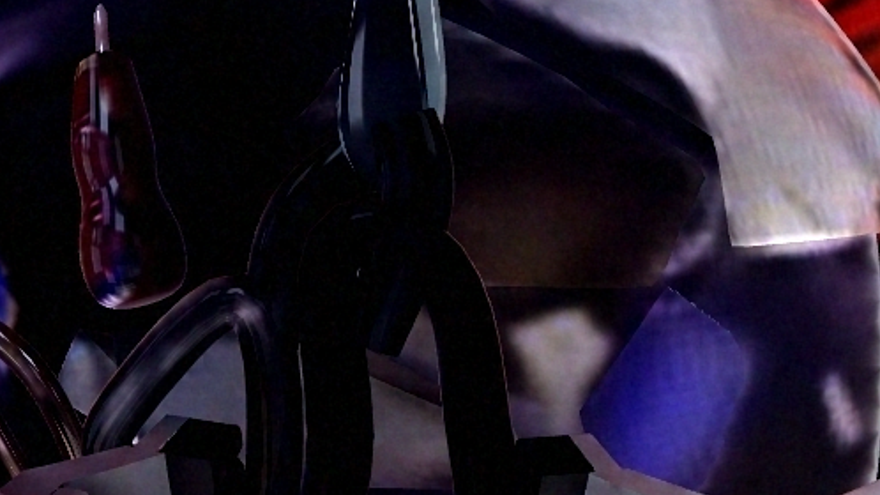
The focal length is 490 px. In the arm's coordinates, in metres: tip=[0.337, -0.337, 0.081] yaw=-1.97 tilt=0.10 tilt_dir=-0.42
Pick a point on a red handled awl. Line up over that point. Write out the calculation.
Red handled awl: pixel (113, 244)
Where the gripper would land: (381, 390)
Error right in the picture ≈ -0.065 m
Error up in the picture ≈ 0.039 m
Picture right, in the arm's axes = (cos(yaw), sin(yaw)) = (cos(-1.97), sin(-1.97)) = (-0.389, -0.921)
Picture up, in the arm's axes = (-sin(yaw), cos(yaw)) = (0.921, -0.389)
Move = error right * picture right + error up * picture up = -0.065 * (-0.389, -0.921) + 0.039 * (0.921, -0.389) = (0.061, 0.045) m
New position = tip + move = (0.337, -0.337) + (0.061, 0.045) = (0.398, -0.292) m
Distance to move = sqrt(0.061^2 + 0.045^2) = 0.076 m
Lined up already (within 0.02 m)? 0.076 >= 0.02, so no
